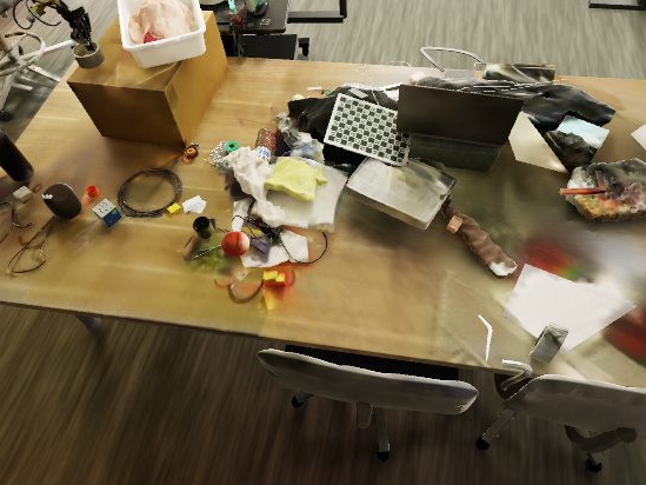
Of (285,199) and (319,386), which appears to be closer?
(319,386)

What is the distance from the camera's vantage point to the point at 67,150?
180.4cm

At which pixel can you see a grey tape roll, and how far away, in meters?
(77, 53), 1.599 meters

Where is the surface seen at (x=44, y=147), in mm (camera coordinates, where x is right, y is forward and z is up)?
(-1051, 1819, 357)

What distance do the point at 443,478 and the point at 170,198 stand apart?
138.9cm

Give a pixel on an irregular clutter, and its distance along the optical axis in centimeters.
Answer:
[635, 180], 149.4 centimeters

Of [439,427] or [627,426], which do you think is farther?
[439,427]

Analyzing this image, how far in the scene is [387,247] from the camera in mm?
1479

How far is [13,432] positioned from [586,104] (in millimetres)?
2484

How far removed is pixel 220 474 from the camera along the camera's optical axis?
5.914ft

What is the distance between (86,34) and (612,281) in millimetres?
1779

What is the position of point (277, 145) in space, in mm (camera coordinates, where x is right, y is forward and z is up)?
(-164, 1725, 347)

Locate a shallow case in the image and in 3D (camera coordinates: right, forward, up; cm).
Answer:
[393, 197], at (21.6, 147.7, 13.9)

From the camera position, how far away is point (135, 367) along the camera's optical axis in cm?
205.4

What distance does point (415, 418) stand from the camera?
1870 mm

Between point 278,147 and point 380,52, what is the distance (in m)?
1.75

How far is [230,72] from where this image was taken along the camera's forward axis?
6.551ft

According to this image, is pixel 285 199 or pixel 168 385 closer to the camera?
pixel 285 199

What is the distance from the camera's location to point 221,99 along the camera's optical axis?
1.91 meters

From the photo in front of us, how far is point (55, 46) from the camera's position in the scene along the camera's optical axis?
10.418ft
